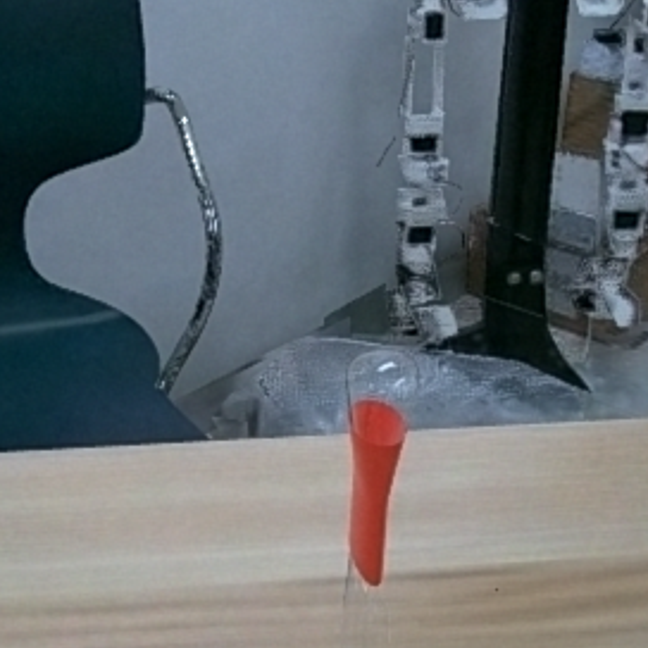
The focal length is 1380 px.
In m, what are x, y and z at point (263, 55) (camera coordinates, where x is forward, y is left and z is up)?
(1.677, 0.075, 0.330)

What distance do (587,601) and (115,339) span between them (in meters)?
0.783

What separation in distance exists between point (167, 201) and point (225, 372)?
11.53 inches

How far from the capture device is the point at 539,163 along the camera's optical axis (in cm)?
179.0

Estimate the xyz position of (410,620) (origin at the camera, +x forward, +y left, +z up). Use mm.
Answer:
(398, -24, -83)

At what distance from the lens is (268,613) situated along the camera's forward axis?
1.305 ft

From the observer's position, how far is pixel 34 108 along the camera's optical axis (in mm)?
1056

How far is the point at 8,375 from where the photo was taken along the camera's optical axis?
3.629ft

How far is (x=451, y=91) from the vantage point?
200.7cm

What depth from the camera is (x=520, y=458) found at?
0.470 meters

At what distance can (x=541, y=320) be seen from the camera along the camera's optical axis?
187.7 centimetres

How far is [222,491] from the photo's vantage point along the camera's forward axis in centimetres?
44.8

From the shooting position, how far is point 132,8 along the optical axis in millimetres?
1024

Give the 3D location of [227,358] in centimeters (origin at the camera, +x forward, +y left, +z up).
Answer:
(183.0, 12.8, -4.4)
